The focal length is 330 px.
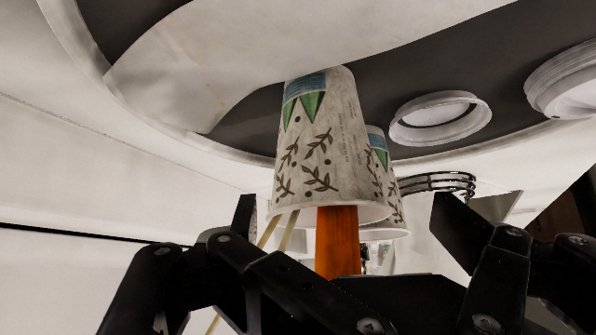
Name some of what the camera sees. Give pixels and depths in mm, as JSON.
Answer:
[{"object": "wooden stick", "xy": [294, 214], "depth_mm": 210}, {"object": "pale stick", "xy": [262, 239], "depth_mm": 213}, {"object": "white lid", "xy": [455, 105], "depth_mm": 311}, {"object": "black wire paper towel holder", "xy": [471, 191], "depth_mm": 574}]

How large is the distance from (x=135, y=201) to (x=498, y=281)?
417 mm

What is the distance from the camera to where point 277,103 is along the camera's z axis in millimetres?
300

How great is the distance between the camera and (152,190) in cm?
43.9

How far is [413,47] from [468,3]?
0.344 feet

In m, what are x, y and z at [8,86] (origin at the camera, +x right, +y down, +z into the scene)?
(-0.261, -0.073, 0.294)

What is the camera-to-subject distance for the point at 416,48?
0.771ft

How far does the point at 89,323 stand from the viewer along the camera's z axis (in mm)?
418

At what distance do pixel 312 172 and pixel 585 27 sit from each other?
0.21 m

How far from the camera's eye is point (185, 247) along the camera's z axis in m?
0.58

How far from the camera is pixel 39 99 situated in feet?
1.03

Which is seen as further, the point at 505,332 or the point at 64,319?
the point at 64,319

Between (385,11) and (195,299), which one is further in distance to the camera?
(385,11)

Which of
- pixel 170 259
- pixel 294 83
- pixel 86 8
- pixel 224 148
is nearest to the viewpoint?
pixel 170 259

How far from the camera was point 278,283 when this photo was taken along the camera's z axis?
81 millimetres

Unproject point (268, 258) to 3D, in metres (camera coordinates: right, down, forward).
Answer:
(-0.008, 0.025, 0.091)

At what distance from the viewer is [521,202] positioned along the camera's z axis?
0.81 m

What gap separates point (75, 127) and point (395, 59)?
0.34 metres
